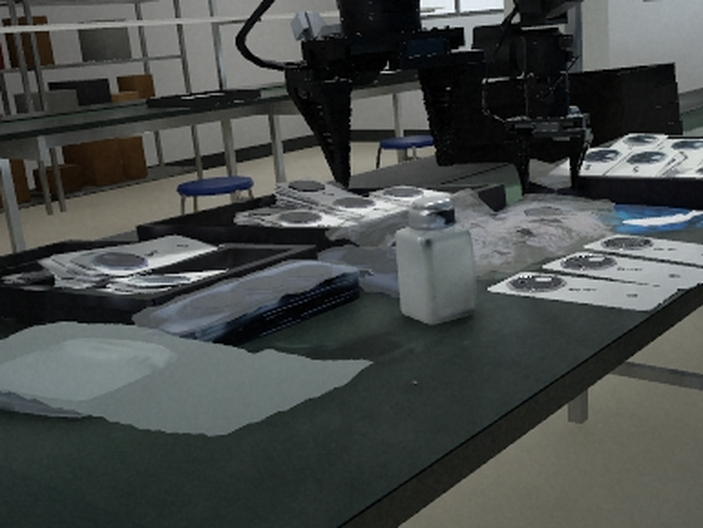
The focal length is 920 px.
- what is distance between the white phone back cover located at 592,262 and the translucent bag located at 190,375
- about 18.0 in
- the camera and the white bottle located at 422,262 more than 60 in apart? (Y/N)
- N
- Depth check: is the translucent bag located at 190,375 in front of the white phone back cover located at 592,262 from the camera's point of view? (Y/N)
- Y
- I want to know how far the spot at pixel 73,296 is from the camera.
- about 36.0 in
